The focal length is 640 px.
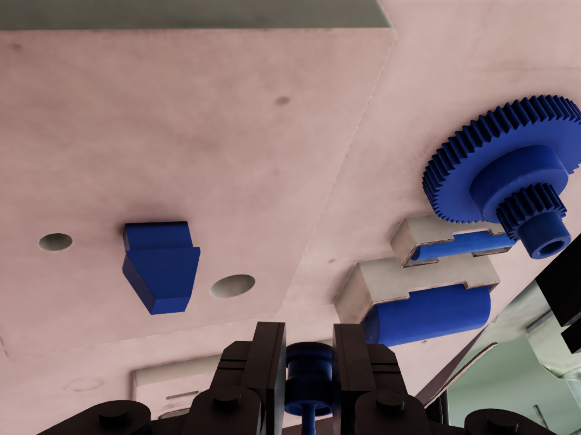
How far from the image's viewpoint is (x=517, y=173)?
0.711 ft

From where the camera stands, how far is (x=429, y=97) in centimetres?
20.0

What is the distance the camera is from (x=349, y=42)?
152mm

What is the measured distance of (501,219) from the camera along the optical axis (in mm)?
229

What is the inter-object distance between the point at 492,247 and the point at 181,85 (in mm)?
174

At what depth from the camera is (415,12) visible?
16.9 centimetres

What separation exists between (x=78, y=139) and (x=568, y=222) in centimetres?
24.5

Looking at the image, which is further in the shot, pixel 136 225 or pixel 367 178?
pixel 367 178

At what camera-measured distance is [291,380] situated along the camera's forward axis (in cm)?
15.6

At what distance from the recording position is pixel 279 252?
0.744 ft

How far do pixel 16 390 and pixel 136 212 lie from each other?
0.518ft

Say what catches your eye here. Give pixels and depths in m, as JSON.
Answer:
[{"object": "large blue gear", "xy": [536, 153], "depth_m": 0.220}, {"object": "small blue block", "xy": [165, 291], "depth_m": 0.176}, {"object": "small blue gear", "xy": [544, 205], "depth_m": 0.217}]

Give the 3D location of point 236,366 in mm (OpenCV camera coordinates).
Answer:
(-12, 32, 138)

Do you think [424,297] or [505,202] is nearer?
[505,202]

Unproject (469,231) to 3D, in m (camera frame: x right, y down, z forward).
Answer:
(0.074, 0.006, 0.265)

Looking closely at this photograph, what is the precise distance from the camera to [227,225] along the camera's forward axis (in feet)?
0.666

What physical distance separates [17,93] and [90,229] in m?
0.056

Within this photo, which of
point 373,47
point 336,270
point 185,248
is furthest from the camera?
point 336,270
